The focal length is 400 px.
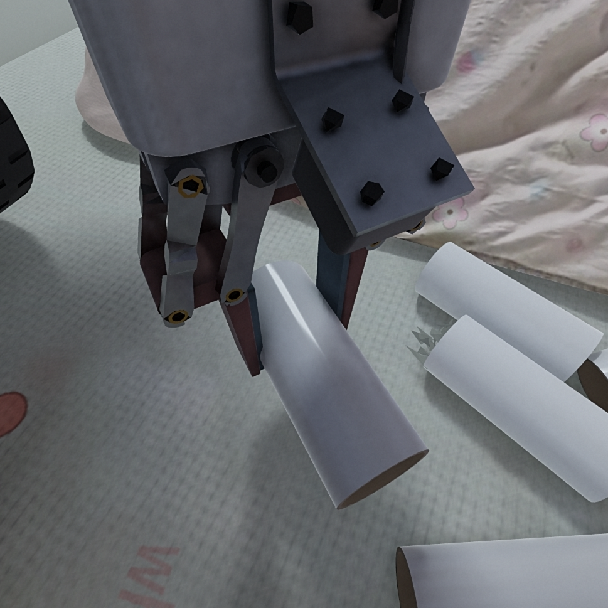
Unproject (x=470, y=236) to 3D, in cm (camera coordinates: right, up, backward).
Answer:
(11.9, 4.8, -28.2)

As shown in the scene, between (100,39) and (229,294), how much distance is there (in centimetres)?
7.6

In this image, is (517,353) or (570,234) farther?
(570,234)

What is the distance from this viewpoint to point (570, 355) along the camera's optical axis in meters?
0.21

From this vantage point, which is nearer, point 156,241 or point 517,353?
point 156,241

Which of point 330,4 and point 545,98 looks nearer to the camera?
point 330,4

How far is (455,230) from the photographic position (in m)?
0.28

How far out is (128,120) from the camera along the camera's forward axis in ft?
0.25

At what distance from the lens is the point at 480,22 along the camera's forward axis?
0.855 ft

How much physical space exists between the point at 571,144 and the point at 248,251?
25.3cm

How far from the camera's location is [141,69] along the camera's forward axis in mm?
67

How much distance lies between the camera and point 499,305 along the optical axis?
233 mm

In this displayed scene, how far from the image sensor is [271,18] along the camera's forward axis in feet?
0.22

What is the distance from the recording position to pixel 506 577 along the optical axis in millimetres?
154

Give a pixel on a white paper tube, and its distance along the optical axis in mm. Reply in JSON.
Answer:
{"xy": [366, 416], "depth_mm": 141}

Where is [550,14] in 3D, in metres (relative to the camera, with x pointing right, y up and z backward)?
(0.156, 0.183, -0.247)

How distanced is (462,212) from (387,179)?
0.24 m

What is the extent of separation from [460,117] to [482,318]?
14.2 cm
